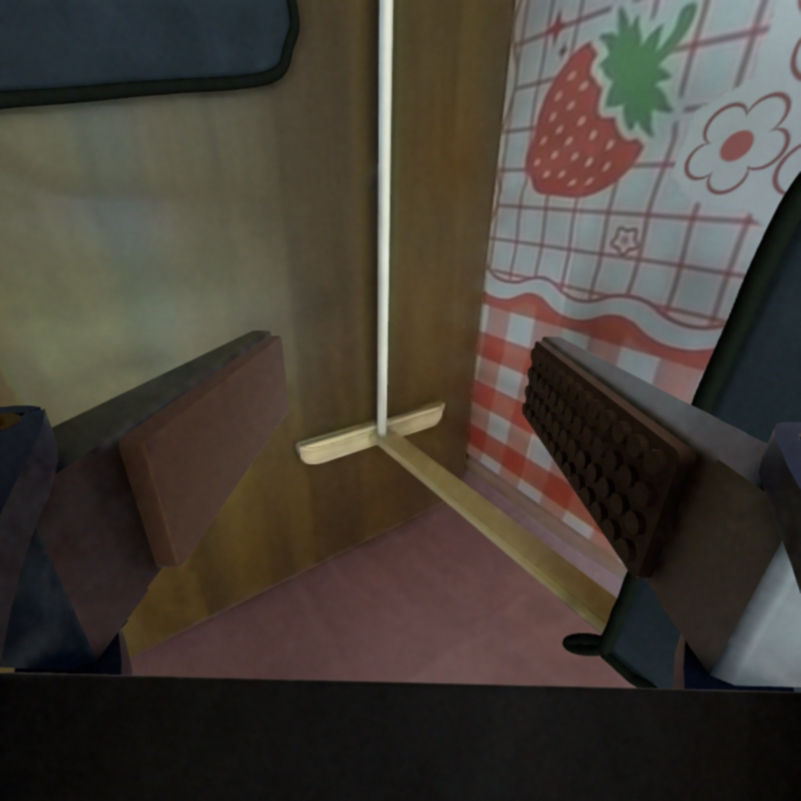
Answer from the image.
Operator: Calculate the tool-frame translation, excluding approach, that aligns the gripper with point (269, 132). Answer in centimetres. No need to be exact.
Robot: It's 12 centimetres left and 12 centimetres up.
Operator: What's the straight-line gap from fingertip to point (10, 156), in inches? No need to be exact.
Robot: Around 13 inches, I'd say.
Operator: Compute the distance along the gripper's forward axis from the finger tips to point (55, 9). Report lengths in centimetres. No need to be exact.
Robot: About 20 centimetres along the axis.
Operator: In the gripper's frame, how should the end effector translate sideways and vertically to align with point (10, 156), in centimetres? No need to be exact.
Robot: You'd move 26 centimetres left and 8 centimetres up.
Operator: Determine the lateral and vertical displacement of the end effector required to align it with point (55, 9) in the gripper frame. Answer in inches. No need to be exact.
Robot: You'd move 8 inches left and 6 inches up.
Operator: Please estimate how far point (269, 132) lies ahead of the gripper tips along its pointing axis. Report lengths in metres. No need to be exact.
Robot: Roughly 0.28 metres.
